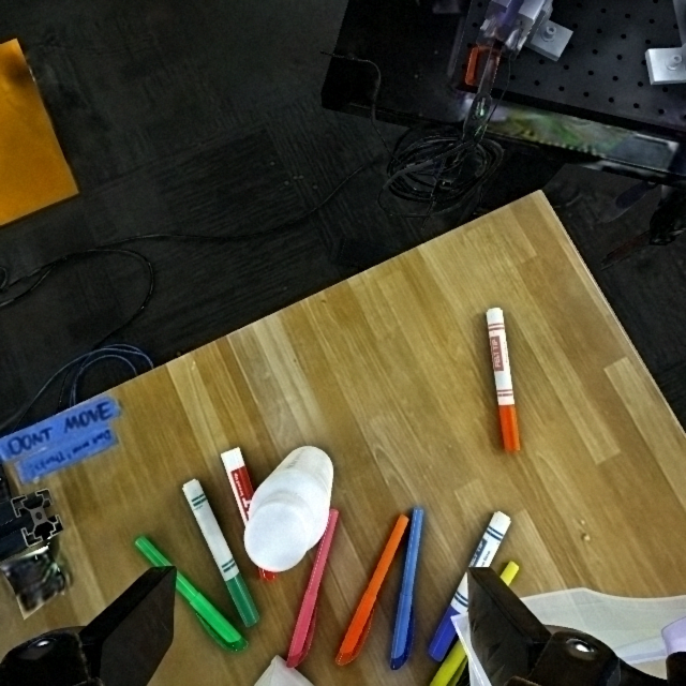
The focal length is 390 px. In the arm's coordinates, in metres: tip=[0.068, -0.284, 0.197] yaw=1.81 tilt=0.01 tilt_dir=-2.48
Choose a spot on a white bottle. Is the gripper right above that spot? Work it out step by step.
White bottle: at (304, 467)
Where the gripper would land: (336, 459)
Error right in the image ≈ -0.020 m
Error up in the image ≈ 0.012 m (as if seen from straight overhead; perspective puts the point's pixel below the landing spot)
Image right, in the arm's axes = (cos(yaw), sin(yaw)) = (cos(1.81), sin(1.81)) = (-0.237, 0.972)
Image up, in the arm's axes = (-sin(yaw), cos(yaw)) = (-0.972, -0.237)
Move = error right × image right + error up × image up = -0.020 × (-0.237, 0.972) + 0.012 × (-0.972, -0.237) = (-0.007, -0.022) m
Target = tip + move = (0.068, -0.284) + (-0.007, -0.022) = (0.061, -0.306) m
Length of the move = √((-0.007)² + (-0.022)²) = 0.023 m
Lined up (within 0.02 m)? 0.023 ≥ 0.02, so no
